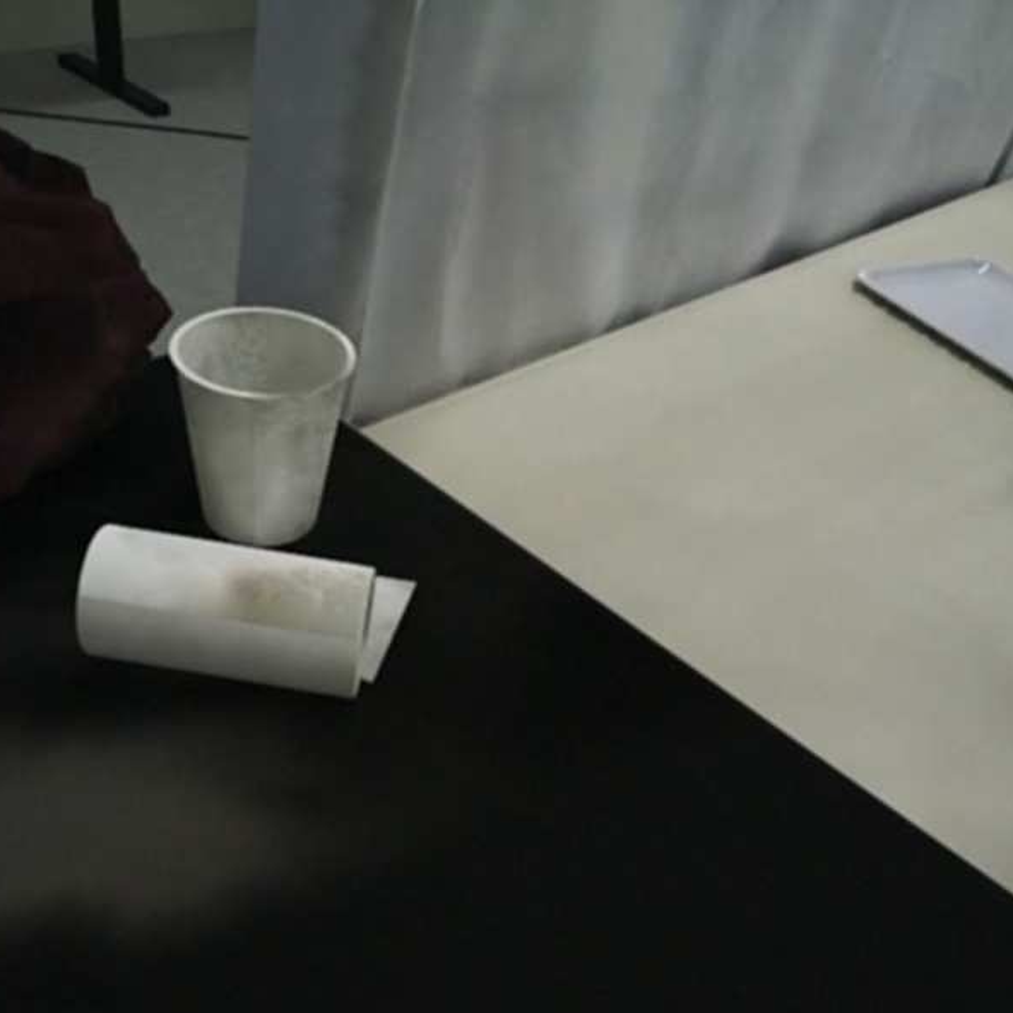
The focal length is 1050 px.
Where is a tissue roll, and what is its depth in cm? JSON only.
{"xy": [322, 640], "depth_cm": 37.3}
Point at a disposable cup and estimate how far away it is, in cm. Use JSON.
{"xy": [252, 404], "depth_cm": 40.7}
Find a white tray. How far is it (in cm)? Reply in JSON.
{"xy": [1007, 302], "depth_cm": 103.8}
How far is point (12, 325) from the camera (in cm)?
35.4
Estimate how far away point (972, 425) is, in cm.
85.1
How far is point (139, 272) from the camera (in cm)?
41.7
